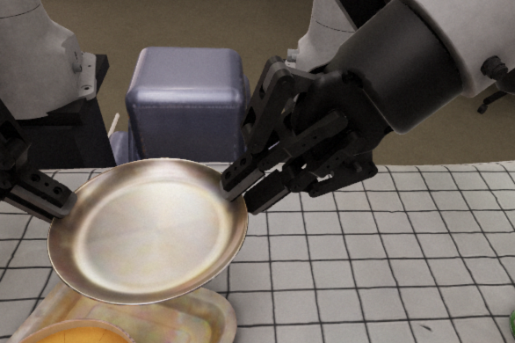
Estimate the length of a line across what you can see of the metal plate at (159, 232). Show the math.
Real span ≈ 14.0 cm
Edges: (47, 252), (247, 211)
Span in pixels = √((247 − 47)² + (252 − 211)²) = 204 px
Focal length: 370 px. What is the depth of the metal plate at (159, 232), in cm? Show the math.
Distance = focal length × real span ÷ span in pixels = 370 × 14.0 ÷ 204 = 25.4 cm
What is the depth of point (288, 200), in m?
0.500
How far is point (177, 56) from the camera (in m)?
0.713
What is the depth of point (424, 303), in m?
0.407
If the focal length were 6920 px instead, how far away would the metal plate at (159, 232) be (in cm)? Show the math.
Distance = focal length × real span ÷ span in pixels = 6920 × 14.0 ÷ 204 = 474.9 cm
